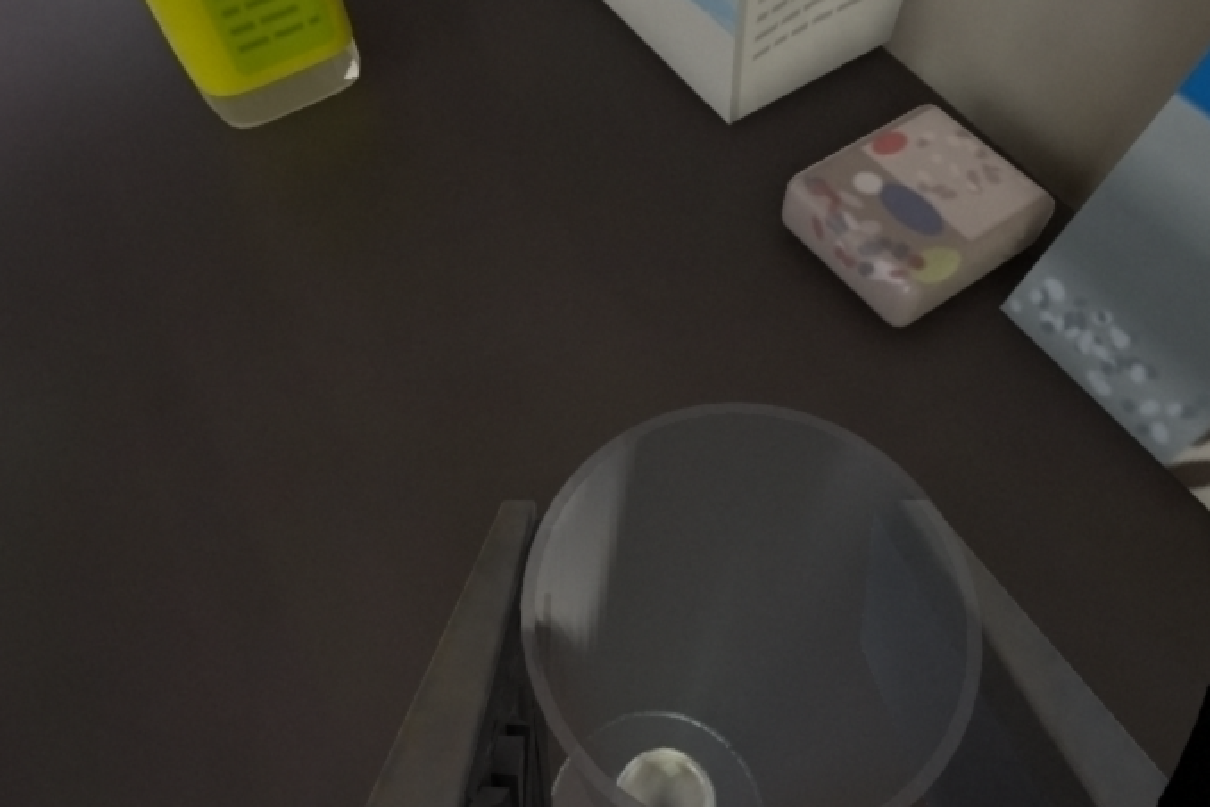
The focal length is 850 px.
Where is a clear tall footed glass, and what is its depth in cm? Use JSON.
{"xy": [696, 716], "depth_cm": 14.6}
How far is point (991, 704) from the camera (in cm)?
6.8
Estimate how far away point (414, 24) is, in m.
0.317
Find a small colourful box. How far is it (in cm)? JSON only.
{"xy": [905, 261], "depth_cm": 23.3}
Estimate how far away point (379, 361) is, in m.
0.241
